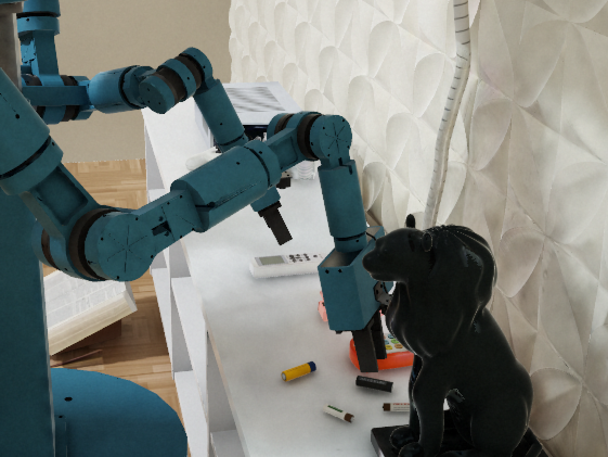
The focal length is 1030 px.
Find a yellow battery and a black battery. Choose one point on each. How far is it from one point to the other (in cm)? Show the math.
Yellow battery: at (288, 372), depth ≈ 136.2 cm
Black battery: at (376, 382), depth ≈ 134.6 cm
Difference across the image ≈ 11.6 cm
Depth difference = 136.2 − 134.6 = 1.6 cm
Total distance = √(difference across the image² + depth difference²) = √(11.6² + 1.6²) = 11.7 cm
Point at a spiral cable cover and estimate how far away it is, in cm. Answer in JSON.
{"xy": [458, 74], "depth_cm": 154.7}
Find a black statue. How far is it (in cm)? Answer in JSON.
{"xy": [431, 275], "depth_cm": 107.3}
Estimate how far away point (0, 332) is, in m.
1.467
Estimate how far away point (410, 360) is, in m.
1.410
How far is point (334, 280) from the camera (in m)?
1.243
